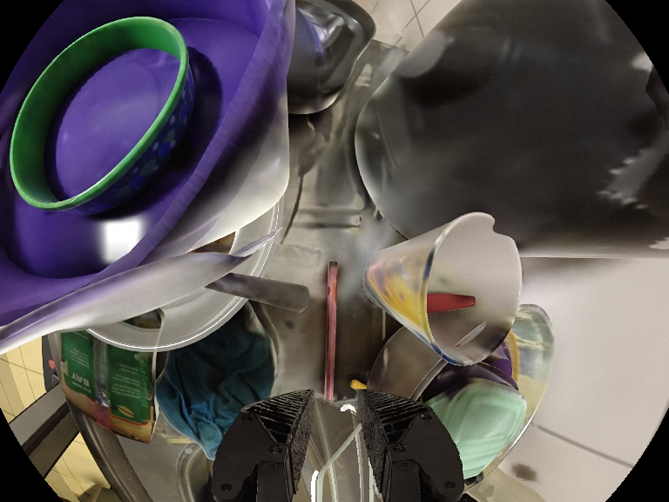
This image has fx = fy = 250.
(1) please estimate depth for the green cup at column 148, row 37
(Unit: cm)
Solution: 6.8
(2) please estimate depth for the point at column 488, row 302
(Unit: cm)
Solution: 15.4
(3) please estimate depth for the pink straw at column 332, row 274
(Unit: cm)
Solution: 21.1
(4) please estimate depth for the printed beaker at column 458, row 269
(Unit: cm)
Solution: 18.4
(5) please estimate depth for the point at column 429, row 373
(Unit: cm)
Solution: 13.5
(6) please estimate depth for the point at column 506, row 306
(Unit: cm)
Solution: 14.0
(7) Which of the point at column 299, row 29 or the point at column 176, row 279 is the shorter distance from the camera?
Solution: point at column 176, row 279
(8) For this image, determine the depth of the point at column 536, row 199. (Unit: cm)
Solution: 9.1
